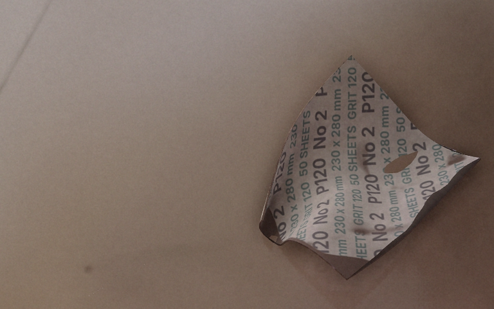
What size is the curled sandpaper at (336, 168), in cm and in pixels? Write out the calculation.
Real size ≈ 8.2 cm
Edges: (289, 131), (413, 229)
Size in pixels = √((413 - 289)² + (229 - 131)²) = 158 px
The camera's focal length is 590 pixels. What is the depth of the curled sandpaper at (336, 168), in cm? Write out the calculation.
Depth = focal length × real size / size in pixels = 590 × 8.2 / 158 = 30.6 cm
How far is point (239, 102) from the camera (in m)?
0.361
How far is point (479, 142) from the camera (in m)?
0.327
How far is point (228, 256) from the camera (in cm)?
31.2
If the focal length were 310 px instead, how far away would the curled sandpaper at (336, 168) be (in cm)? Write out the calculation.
Depth = focal length × real size / size in pixels = 310 × 8.2 / 158 = 16.1 cm
